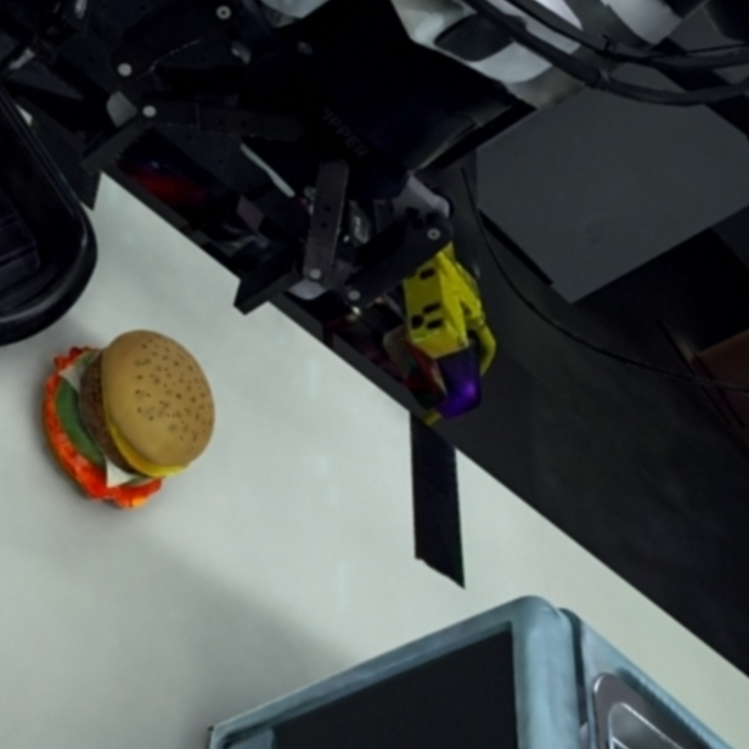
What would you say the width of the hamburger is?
About 8.0 cm.
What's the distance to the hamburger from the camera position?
About 58.7 cm.
